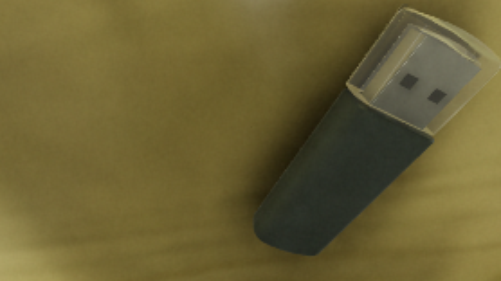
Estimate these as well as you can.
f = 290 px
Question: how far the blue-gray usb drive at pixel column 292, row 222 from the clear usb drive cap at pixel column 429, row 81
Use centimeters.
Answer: Approximately 3.6 centimetres.

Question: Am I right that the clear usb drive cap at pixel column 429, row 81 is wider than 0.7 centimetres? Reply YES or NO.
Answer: YES

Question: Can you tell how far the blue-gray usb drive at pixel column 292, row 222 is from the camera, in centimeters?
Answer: Roughly 6.2 centimetres.

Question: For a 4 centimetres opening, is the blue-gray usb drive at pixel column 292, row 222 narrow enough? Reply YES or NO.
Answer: YES

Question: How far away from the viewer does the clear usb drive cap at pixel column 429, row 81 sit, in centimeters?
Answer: Estimated at 4.5 centimetres.

